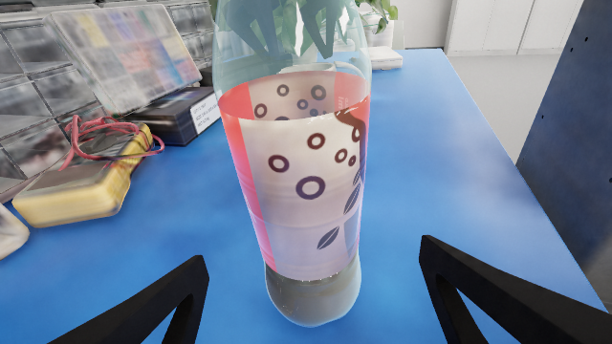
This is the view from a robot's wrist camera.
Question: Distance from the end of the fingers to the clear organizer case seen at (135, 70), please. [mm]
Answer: 425 mm

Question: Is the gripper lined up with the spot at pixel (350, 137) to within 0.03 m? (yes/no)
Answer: no

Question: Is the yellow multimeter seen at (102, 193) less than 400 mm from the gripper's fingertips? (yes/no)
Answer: yes

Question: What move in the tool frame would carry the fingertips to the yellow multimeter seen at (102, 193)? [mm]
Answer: left 201 mm, then down 53 mm, then forward 144 mm

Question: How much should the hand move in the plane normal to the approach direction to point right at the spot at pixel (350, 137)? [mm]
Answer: right 14 mm, then up 48 mm

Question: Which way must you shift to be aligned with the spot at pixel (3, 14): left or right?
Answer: left

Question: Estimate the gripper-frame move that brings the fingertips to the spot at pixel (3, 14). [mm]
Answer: left 337 mm, then up 108 mm, then forward 259 mm

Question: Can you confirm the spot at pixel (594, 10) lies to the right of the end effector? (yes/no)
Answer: yes

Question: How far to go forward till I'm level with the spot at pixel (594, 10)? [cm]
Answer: 21.7 cm

